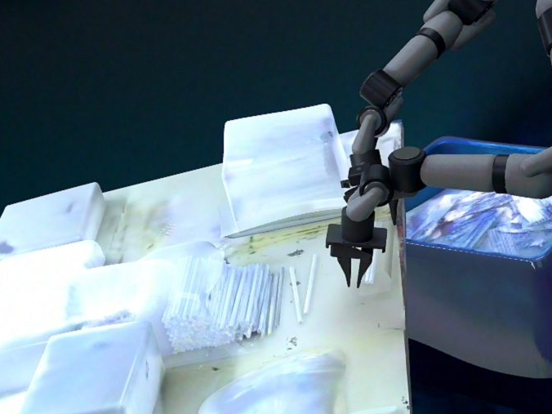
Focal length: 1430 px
### What's the distance from my viewpoint to the white rectangular block seen at x=301, y=182?
2.77 m

### What's the length of the vector from the white rectangular block seen at x=301, y=182 to the surface at x=18, y=234?
0.66 m

### How far into the scene is the surface at x=260, y=166, counting from the camera?
2.76 m

### Which of the surface at x=416, y=175 or the surface at x=264, y=210 is the shorter distance from the camera?
the surface at x=416, y=175

### please estimate depth for the surface at x=367, y=171
2.38 m

### distance camera the surface at x=316, y=260
2.65 m

### So how far is the surface at x=367, y=171 from the surface at x=316, y=260?
0.32 m

### From this vantage point, how far off is the surface at x=122, y=269?
2.67 m

